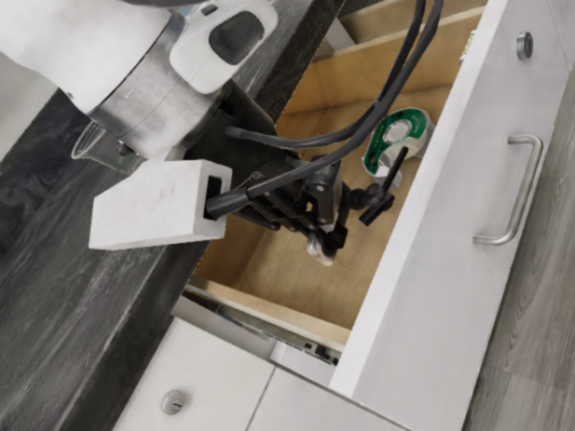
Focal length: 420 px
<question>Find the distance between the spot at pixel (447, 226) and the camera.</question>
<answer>31.4 centimetres.</answer>
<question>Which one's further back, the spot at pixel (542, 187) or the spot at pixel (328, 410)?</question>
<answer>The spot at pixel (542, 187).</answer>
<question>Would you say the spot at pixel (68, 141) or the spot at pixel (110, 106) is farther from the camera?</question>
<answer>The spot at pixel (68, 141).</answer>
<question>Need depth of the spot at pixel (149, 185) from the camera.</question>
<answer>24.0 centimetres.</answer>
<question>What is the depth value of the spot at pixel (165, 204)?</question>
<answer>22.2 centimetres.</answer>
